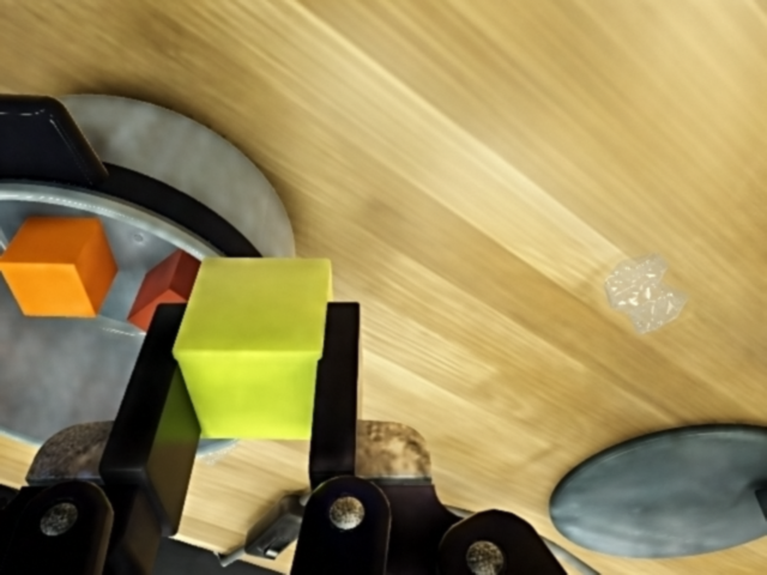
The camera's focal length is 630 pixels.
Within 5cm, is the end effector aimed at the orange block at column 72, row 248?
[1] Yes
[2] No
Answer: [2] No
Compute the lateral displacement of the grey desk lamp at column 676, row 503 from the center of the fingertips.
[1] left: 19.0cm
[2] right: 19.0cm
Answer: [2] right: 19.0cm
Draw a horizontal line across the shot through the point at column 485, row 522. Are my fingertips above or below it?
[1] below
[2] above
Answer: [2] above
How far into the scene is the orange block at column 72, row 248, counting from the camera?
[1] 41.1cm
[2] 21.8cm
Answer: [2] 21.8cm
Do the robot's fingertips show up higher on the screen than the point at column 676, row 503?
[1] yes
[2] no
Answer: [1] yes
